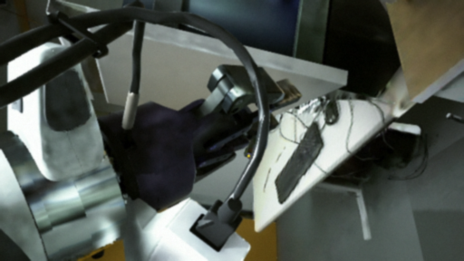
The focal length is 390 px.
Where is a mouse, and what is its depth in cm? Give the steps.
Location: (332, 108)
Opposite edges: (332, 99), (332, 124)
Size in the image = 124 - 99 = 25 px
True size ≈ 9.8 cm
Distance from the camera = focal length · true size / size in the image = 390 · 9.8 / 25 = 152.9 cm
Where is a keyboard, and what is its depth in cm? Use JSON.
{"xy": [304, 149], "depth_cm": 168.5}
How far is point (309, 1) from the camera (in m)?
0.44
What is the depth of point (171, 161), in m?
0.25
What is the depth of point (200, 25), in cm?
14.6
